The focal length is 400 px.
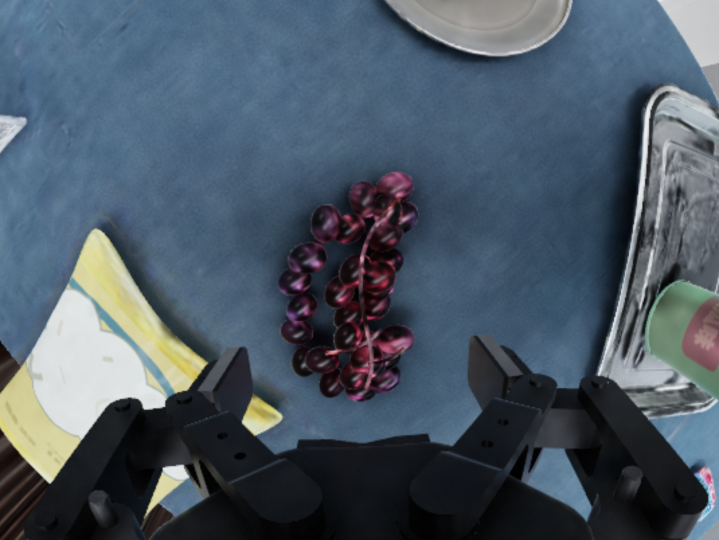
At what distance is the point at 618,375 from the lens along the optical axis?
0.258 m

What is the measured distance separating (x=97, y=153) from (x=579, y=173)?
0.317 m

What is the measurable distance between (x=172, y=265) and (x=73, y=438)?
155 mm

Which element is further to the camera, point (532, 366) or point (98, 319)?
point (532, 366)

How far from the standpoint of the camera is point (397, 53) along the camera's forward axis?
21.0cm

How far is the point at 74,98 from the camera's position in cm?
20.6

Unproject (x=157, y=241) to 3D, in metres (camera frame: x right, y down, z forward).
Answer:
(-0.128, -0.019, 0.230)

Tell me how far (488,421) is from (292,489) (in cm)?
4.5

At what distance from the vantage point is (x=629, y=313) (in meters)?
0.247

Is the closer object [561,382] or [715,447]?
[561,382]

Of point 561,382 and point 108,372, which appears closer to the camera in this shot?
point 108,372

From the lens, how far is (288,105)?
0.705ft

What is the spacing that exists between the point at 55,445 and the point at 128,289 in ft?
0.507

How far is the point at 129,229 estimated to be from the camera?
22.7cm

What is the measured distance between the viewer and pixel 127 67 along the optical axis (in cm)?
20.4

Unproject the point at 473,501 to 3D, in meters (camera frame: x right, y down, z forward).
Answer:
(0.019, 0.037, 0.054)

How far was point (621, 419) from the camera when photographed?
0.260 feet
